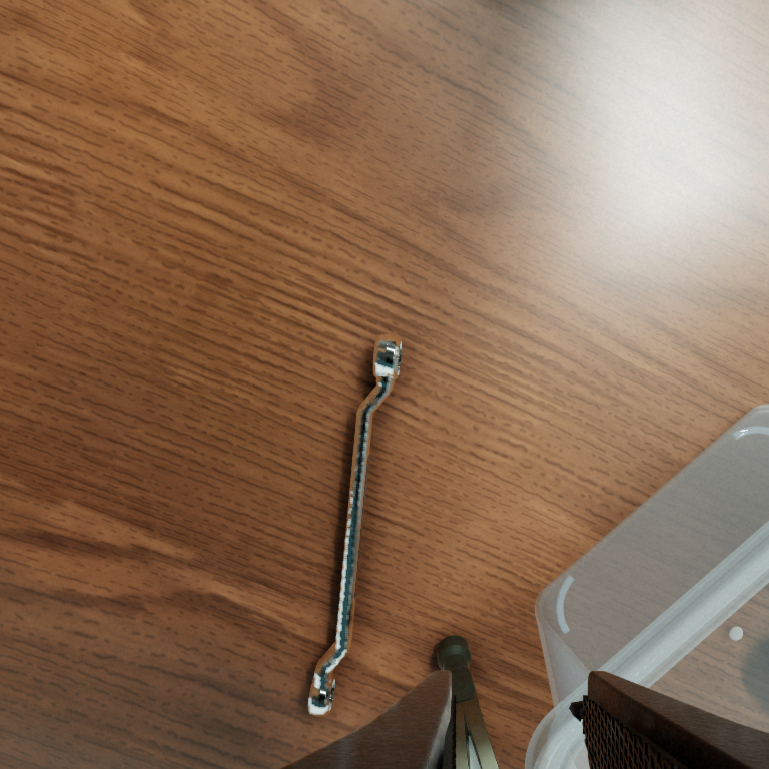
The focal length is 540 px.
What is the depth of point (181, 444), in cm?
23.3
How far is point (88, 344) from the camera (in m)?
0.23
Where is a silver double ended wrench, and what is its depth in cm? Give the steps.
Location: (357, 488)
Endpoints: (320, 716), (388, 334)
Size in the image = √((388 - 320)² + (716 - 334)²) = 388 px
True size ≈ 16.1 cm
Distance from the camera = focal length × true size / size in the image = 540 × 16.1 / 388 = 22.4 cm
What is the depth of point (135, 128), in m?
0.23
